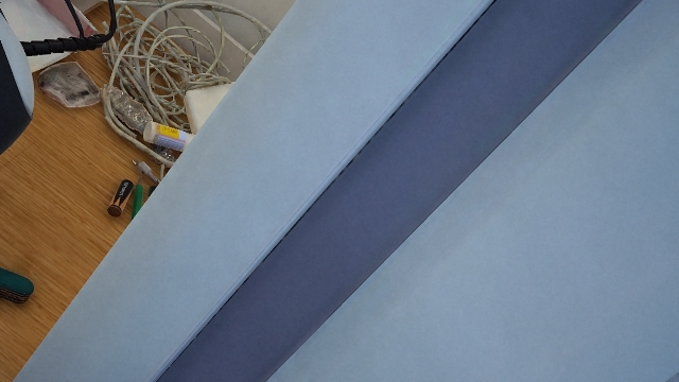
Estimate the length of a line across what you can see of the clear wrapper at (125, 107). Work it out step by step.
Actual size ≈ 6.4 cm
Endpoints: (103, 87), (146, 125)
Apparent size = √((146 - 103)² + (125 - 87)²) = 57 px
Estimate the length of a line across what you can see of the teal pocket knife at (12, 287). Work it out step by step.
Actual size ≈ 2.3 cm
Endpoints: (8, 300), (18, 274)
Apparent size = √((18 - 8)² + (300 - 274)²) = 28 px
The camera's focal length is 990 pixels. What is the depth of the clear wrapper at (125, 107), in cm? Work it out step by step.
Depth = focal length · actual size / apparent size = 990 · 6.4 / 57 = 111.2 cm
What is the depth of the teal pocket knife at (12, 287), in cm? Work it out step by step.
Depth = focal length · actual size / apparent size = 990 · 2.3 / 28 = 81.3 cm
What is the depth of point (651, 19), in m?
0.391
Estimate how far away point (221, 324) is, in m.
0.532
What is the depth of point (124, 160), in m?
1.065
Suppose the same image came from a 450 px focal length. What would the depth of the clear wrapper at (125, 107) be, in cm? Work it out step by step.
Depth = focal length · actual size / apparent size = 450 · 6.4 / 57 = 50.5 cm
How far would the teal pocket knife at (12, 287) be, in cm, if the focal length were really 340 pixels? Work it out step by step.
Depth = focal length · actual size / apparent size = 340 · 2.3 / 28 = 27.9 cm
